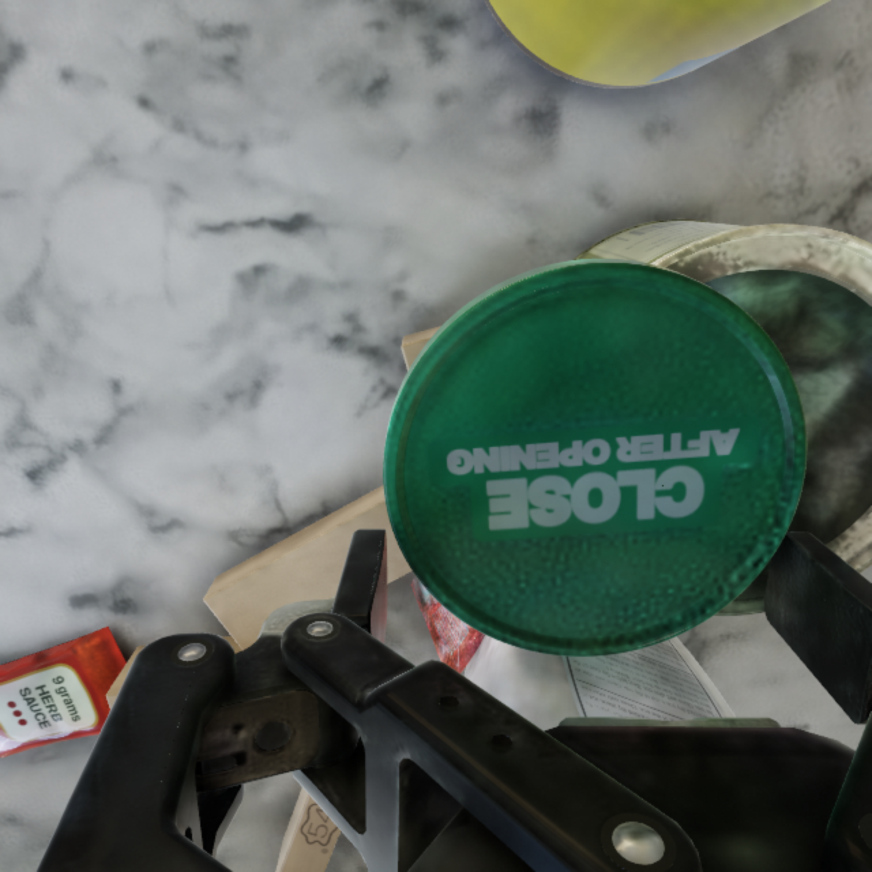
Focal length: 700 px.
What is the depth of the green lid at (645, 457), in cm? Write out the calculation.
Actual size ≈ 8.5 cm
Edge pixels: (383, 457), (806, 457)
Apparent size = 806 − 383 = 423 px
Distance from the camera = focal length × actual size / apparent size = 700 × 8.5 / 423 = 14.1 cm
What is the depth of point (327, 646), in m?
0.105
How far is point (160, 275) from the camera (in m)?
0.196
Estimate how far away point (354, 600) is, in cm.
12.3
